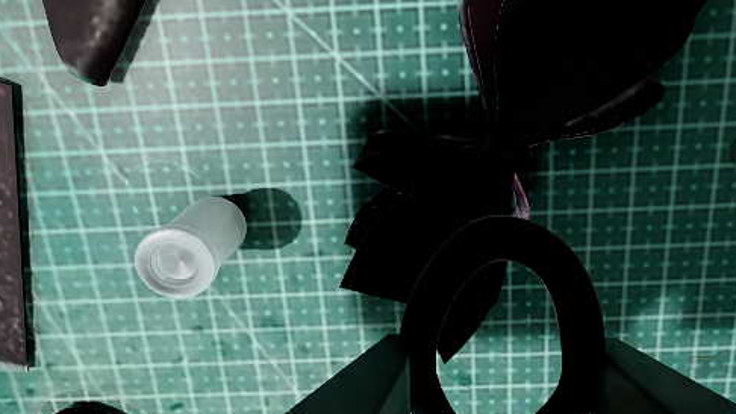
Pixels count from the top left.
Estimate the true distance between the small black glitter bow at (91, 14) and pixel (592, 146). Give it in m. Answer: around 0.118 m
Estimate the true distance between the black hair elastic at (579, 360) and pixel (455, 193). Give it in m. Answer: around 0.051 m
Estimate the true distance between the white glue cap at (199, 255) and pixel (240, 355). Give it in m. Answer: around 0.051 m
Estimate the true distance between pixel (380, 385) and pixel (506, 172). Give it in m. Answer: around 0.068 m
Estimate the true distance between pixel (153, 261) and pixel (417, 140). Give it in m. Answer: around 0.064 m
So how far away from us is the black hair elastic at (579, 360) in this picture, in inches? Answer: around 3.9 in
